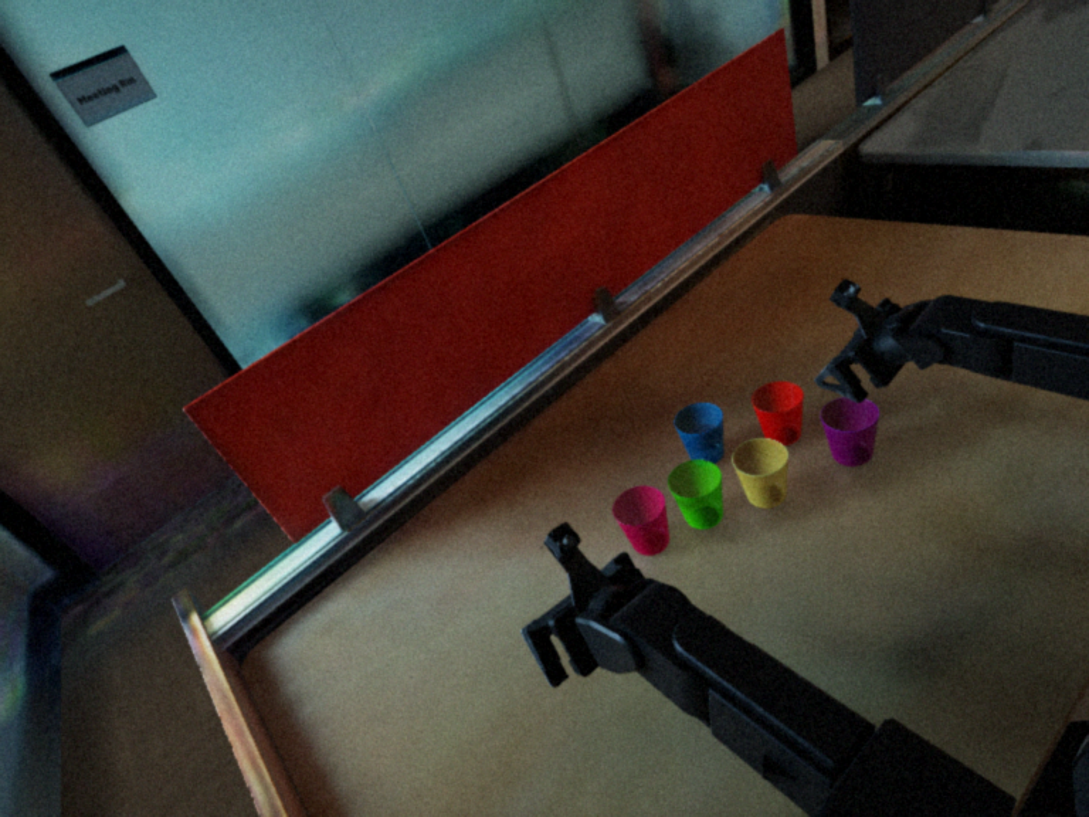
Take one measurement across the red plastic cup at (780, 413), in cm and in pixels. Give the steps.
Actual size ~ 6.8 cm
Opposite edges: (756, 413), (802, 413)
Size in pixels = 802 - 756 = 46 px
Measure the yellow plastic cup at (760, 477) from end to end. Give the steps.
Actual size ~ 10.1 cm
Opposite edges: (760, 438), (760, 507)
Size in pixels = 507 - 438 = 69 px
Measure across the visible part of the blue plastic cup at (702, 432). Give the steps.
Actual size ~ 6.8 cm
Opposite edges: (679, 434), (722, 432)
Size in pixels = sqrt((722 - 679)**2 + (434 - 432)**2) = 43 px
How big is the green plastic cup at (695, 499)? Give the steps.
Actual size ~ 10.2 cm
Opposite edges: (693, 459), (697, 528)
Size in pixels = sqrt((697 - 693)**2 + (528 - 459)**2) = 69 px
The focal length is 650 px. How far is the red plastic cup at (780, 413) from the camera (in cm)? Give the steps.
Depth = focal length * actual size / size in pixels = 650 * 6.8 / 46 = 96.1 cm
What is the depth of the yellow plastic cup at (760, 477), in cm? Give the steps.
Depth = focal length * actual size / size in pixels = 650 * 10.1 / 69 = 95.1 cm
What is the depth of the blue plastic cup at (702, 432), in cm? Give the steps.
Depth = focal length * actual size / size in pixels = 650 * 6.8 / 43 = 102.8 cm
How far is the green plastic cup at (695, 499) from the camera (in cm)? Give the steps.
Depth = focal length * actual size / size in pixels = 650 * 10.2 / 69 = 96.1 cm
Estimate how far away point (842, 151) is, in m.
1.783
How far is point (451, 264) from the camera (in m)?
1.179
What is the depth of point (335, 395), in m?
1.112
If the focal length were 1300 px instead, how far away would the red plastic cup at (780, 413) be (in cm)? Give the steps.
Depth = focal length * actual size / size in pixels = 1300 * 6.8 / 46 = 192.2 cm
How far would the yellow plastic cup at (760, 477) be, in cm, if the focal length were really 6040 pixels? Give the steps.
Depth = focal length * actual size / size in pixels = 6040 * 10.1 / 69 = 884.1 cm
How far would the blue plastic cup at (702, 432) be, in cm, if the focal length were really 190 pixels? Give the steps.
Depth = focal length * actual size / size in pixels = 190 * 6.8 / 43 = 30.0 cm
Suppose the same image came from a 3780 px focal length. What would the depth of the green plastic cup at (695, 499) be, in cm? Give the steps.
Depth = focal length * actual size / size in pixels = 3780 * 10.2 / 69 = 558.8 cm
